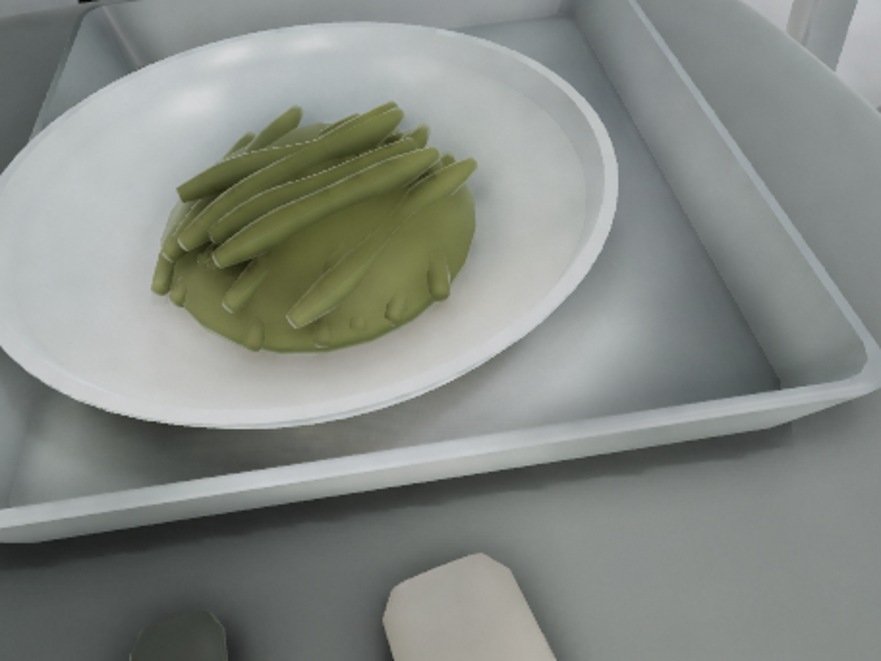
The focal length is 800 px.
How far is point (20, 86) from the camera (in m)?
0.29
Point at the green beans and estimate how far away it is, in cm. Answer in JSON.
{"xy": [319, 273], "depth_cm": 18.0}
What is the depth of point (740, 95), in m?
0.26
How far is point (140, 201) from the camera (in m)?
0.22
